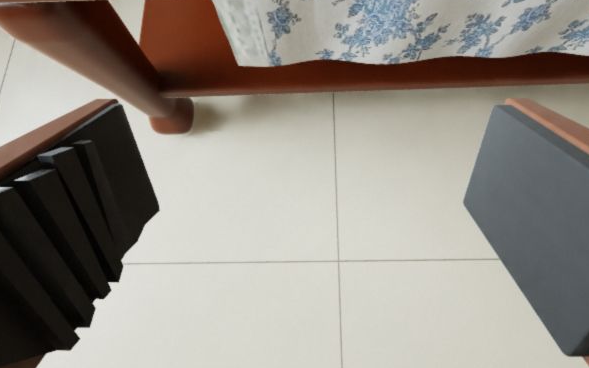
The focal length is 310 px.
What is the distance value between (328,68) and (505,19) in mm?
310

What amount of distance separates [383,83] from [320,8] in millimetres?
298

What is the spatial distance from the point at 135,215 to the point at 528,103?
8.1cm

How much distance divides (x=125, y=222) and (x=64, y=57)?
18.41 inches

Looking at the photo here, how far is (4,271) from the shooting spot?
39 mm

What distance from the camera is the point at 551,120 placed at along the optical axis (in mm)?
48

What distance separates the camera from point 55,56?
15.99 inches

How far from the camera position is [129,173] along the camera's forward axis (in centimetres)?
6.4

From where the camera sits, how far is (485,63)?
524mm

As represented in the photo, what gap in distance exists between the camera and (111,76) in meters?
0.464

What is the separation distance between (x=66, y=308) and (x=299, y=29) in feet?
0.995

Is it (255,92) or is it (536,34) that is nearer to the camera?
(536,34)

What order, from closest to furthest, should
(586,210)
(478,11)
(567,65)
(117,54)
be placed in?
(586,210) < (478,11) < (117,54) < (567,65)

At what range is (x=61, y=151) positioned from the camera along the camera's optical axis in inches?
1.79

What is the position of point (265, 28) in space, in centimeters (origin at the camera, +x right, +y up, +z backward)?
(-2.7, 15.2, -29.0)

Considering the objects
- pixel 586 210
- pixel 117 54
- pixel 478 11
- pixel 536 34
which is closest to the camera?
pixel 586 210

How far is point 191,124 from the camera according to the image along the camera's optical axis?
2.252 ft

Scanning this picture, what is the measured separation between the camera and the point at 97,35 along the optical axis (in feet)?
1.278

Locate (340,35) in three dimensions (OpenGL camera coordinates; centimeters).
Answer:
(4.9, 15.6, -30.6)

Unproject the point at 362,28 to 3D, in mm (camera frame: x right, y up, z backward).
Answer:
(69, 156, -291)

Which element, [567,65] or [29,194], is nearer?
[29,194]
